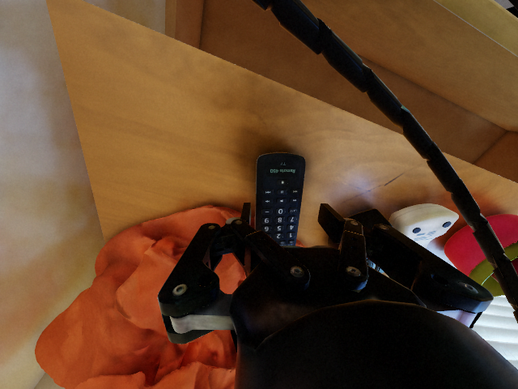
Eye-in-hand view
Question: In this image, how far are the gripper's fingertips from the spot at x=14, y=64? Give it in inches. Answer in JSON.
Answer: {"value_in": 11.2}

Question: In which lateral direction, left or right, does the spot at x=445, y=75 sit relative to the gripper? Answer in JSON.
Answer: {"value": "right"}

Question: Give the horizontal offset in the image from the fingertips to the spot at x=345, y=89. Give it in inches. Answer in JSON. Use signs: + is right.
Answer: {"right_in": 6.1}

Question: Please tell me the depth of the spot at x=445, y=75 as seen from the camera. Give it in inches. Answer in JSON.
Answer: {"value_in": 10.2}

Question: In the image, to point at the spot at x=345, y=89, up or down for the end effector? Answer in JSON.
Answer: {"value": "up"}

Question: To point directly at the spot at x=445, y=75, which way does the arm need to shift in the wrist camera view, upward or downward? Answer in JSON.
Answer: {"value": "up"}

